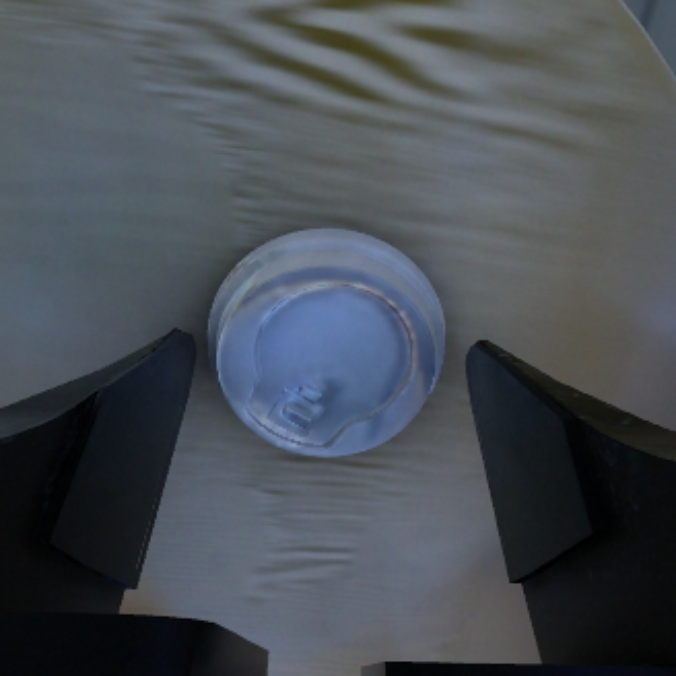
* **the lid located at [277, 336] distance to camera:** 14.6 cm
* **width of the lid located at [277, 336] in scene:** 7.7 cm
